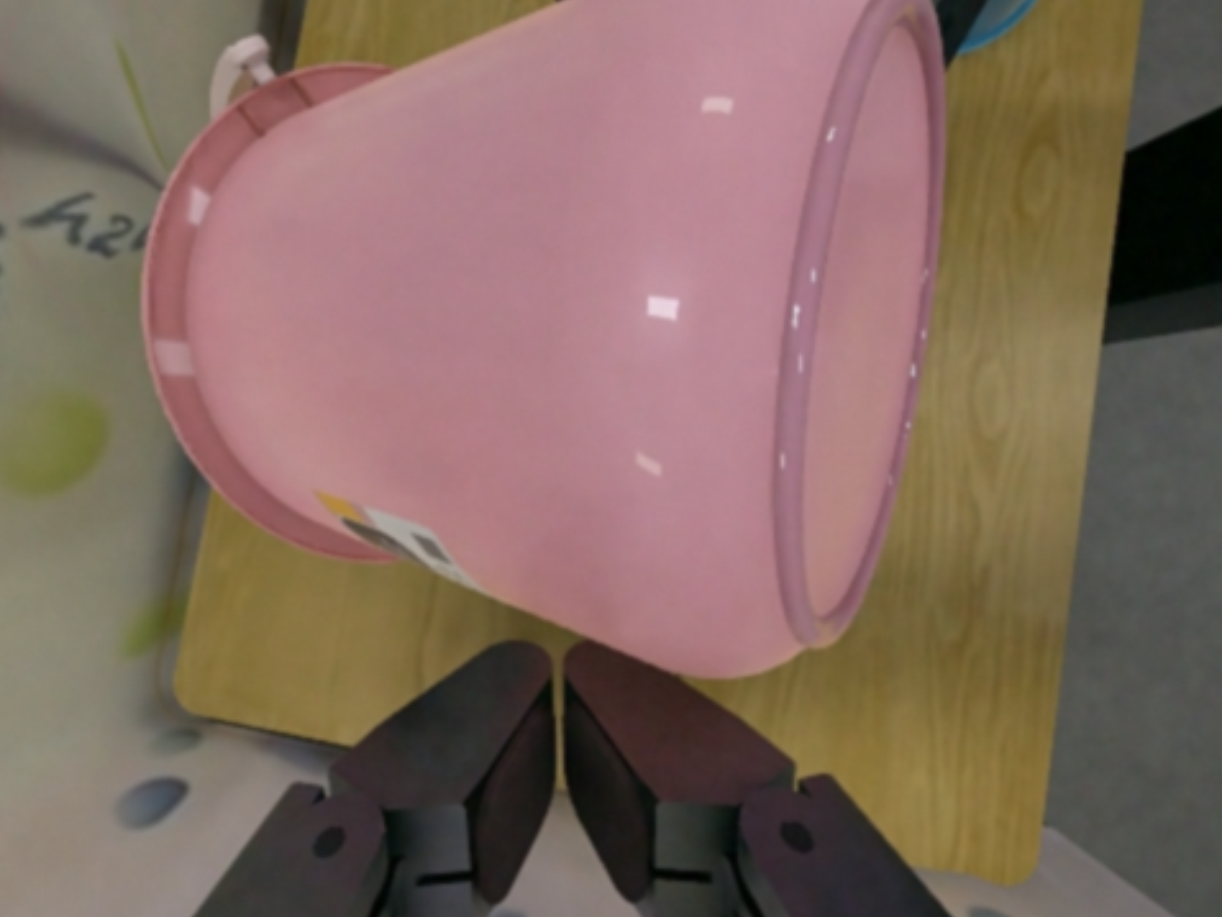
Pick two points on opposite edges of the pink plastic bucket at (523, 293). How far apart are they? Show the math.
Real span ≈ 23.7 cm
Opposite edges: (182, 157), (927, 344)
Apparent span = √((927 − 182)² + (344 − 157)²) = 768 px
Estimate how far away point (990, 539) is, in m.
0.340
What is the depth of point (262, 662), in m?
0.330
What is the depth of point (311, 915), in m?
0.071
